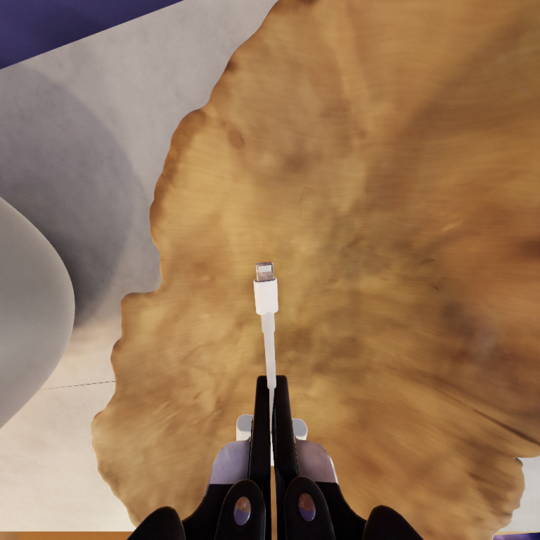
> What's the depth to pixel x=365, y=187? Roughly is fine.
3 inches
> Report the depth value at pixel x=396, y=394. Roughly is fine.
4 inches
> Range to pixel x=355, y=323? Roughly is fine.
4 inches
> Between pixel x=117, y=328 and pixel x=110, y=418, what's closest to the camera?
Pixel x=110, y=418
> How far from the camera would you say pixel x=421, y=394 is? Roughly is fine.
4 inches
